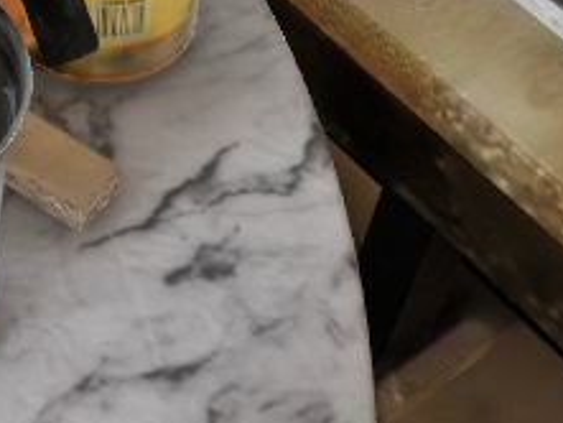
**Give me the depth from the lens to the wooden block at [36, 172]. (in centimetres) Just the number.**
46.1

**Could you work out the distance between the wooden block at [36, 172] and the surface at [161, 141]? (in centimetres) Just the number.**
5.8

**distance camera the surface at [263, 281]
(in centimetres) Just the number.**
46.6

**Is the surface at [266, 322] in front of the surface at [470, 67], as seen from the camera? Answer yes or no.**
yes

